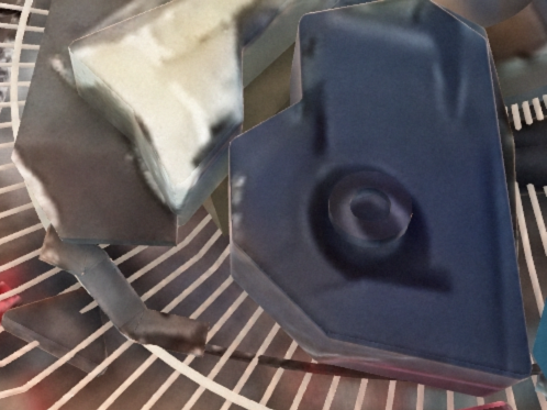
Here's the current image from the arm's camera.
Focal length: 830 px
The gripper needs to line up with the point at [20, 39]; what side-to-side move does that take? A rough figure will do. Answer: left 2 in
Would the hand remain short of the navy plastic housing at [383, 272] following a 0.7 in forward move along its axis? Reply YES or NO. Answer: YES
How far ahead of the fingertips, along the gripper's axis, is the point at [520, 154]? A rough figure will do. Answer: about 3 in
